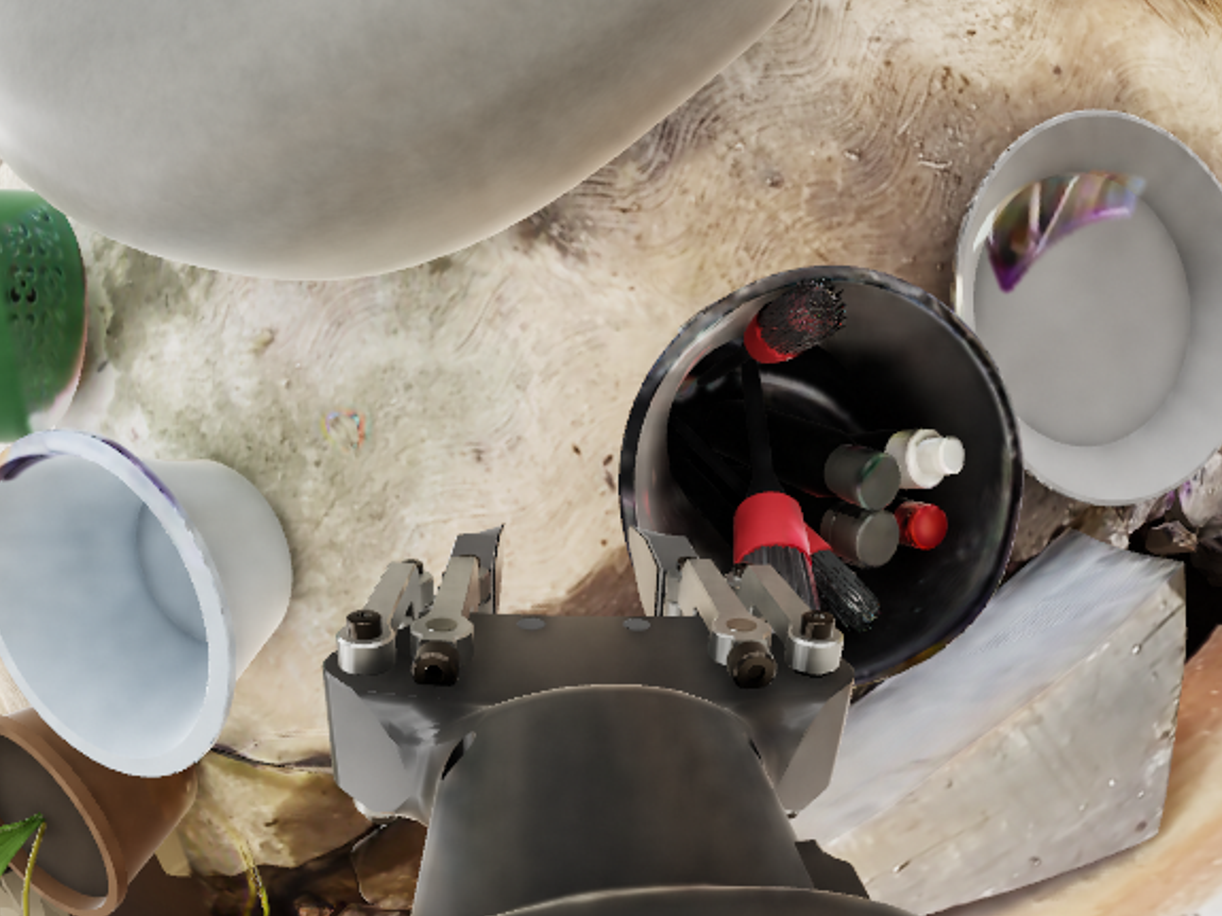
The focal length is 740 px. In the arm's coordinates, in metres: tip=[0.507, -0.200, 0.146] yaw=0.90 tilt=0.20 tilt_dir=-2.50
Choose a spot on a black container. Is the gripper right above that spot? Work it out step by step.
Black container: at (798, 468)
Going straight down, the gripper lands at: (624, 439)
Gap right in the picture ≈ 0.092 m
Gap up in the picture ≈ 0.004 m
Picture right, in the arm's axes = (cos(yaw), sin(yaw)) = (cos(0.90), sin(0.90)) = (0.622, 0.783)
Picture up, in the arm's axes = (-sin(yaw), cos(yaw)) = (-0.783, 0.622)
Move = gap right * picture right + gap up * picture up = 0.092 * (0.622, 0.783) + 0.004 * (-0.783, 0.622) = (0.054, 0.075) m
New position = tip + move = (0.507, -0.200) + (0.054, 0.075) = (0.561, -0.125) m
Length of the move = sqrt(0.054^2 + 0.075^2) = 0.092 m
Lined up (within 0.02 m)? 0.092 >= 0.02, so no
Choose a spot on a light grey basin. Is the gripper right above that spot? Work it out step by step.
Light grey basin: at (1076, 232)
Going straight down, the gripper lands at: (624, 439)
Gap right in the picture ≈ 0.298 m
Gap up in the picture ≈ 0.142 m
Picture right, in the arm's axes = (cos(yaw), sin(yaw)) = (cos(0.90), sin(0.90)) = (0.622, 0.783)
Picture up, in the arm's axes = (-sin(yaw), cos(yaw)) = (-0.783, 0.622)
Move = gap right * picture right + gap up * picture up = 0.298 * (0.622, 0.783) + 0.142 * (-0.783, 0.622) = (0.074, 0.322) m
New position = tip + move = (0.507, -0.200) + (0.074, 0.322) = (0.581, 0.122) m
Length of the move = sqrt(0.074^2 + 0.322^2) = 0.330 m
Lined up (within 0.02 m)? 0.330 >= 0.02, so no
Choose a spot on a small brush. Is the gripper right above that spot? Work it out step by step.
Small brush: at (783, 338)
Going straight down, the gripper lands at: (624, 439)
Gap right in the picture ≈ 0.072 m
Gap up in the picture ≈ 0.064 m
Picture right, in the arm's axes = (cos(yaw), sin(yaw)) = (cos(0.90), sin(0.90)) = (0.622, 0.783)
Picture up, in the arm's axes = (-sin(yaw), cos(yaw)) = (-0.783, 0.622)
Move = gap right * picture right + gap up * picture up = 0.072 * (0.622, 0.783) + 0.064 * (-0.783, 0.622) = (-0.005, 0.096) m
New position = tip + move = (0.507, -0.200) + (-0.005, 0.096) = (0.502, -0.104) m
Length of the move = sqrt((-0.005)^2 + 0.096^2) = 0.096 m
Lined up (within 0.02 m)? 0.096 >= 0.02, so no
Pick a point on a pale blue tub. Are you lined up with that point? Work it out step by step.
Pale blue tub: at (79, 526)
Going straight down, the gripper lands at: (624, 439)
Gap right in the picture ≈ -0.387 m
Gap up in the picture ≈ -0.075 m
Picture right, in the arm's axes = (cos(yaw), sin(yaw)) = (cos(0.90), sin(0.90)) = (0.622, 0.783)
Picture up, in the arm's axes = (-sin(yaw), cos(yaw)) = (-0.783, 0.622)
Move = gap right * picture right + gap up * picture up = -0.387 * (0.622, 0.783) + (-0.075) * (-0.783, 0.622) = (-0.182, -0.350) m
New position = tip + move = (0.507, -0.200) + (-0.182, -0.350) = (0.325, -0.550) m
Length of the move = sqrt((-0.182)^2 + (-0.350)^2) = 0.394 m
Lined up (within 0.02 m)? 0.394 >= 0.02, so no
